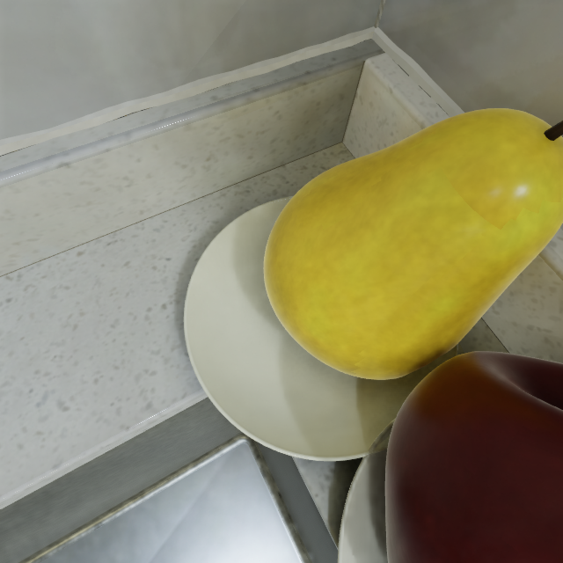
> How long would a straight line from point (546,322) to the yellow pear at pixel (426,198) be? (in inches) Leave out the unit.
3.4
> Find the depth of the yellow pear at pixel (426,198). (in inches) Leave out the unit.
2.6
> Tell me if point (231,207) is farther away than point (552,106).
yep
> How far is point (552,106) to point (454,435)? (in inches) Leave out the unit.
4.0
